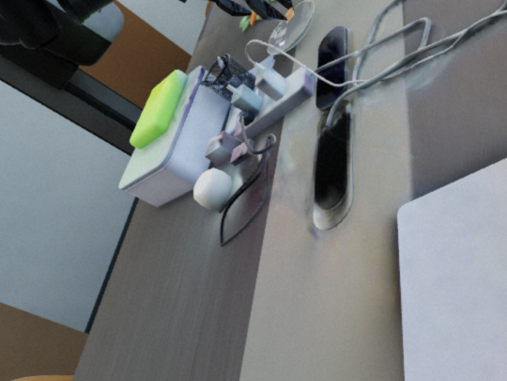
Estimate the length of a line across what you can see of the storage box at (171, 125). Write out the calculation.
Physical size ≈ 28.0 cm
Endpoints: (127, 188), (197, 90)
Size in the image = √((197 - 127)² + (188 - 90)²) = 120 px
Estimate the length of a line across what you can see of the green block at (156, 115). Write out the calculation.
Physical size ≈ 21.0 cm
Endpoints: (142, 148), (178, 69)
Size in the image = √((178 - 142)² + (148 - 69)²) = 87 px
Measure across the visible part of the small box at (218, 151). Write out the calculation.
Physical size ≈ 7.0 cm
Endpoints: (212, 161), (230, 134)
Size in the image = √((230 - 212)² + (161 - 134)²) = 32 px
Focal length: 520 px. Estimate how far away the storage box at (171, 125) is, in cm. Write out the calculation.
Depth = focal length · physical size / size in the image = 520 · 28.0 / 120 = 121.3 cm
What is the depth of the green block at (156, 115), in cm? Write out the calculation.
Depth = focal length · physical size / size in the image = 520 · 21.0 / 87 = 125.5 cm
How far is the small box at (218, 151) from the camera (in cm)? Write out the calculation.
Depth = focal length · physical size / size in the image = 520 · 7.0 / 32 = 113.8 cm
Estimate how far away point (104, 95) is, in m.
1.55
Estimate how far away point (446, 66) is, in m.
0.75
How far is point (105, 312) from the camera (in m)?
1.17
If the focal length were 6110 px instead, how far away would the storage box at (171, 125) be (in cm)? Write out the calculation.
Depth = focal length · physical size / size in the image = 6110 · 28.0 / 120 = 1425.7 cm
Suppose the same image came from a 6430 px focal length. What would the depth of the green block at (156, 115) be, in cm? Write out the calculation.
Depth = focal length · physical size / size in the image = 6430 · 21.0 / 87 = 1552.1 cm
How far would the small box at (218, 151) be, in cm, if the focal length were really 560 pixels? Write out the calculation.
Depth = focal length · physical size / size in the image = 560 · 7.0 / 32 = 122.5 cm
